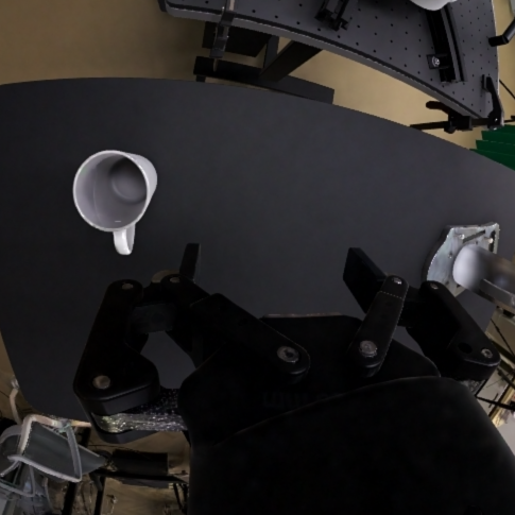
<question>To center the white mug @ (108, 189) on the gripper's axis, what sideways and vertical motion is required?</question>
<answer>It's 7.4 inches to the left and 0.6 inches down in the gripper's frame.</answer>
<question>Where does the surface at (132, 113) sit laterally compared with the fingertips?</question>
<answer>Maybe 6.1 inches to the left.</answer>
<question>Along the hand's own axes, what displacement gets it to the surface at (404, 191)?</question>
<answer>Using the gripper's own axes, the move from the fingertips to the surface at (404, 191) is 11.7 inches to the right, 1.2 inches down and 11.4 inches forward.</answer>
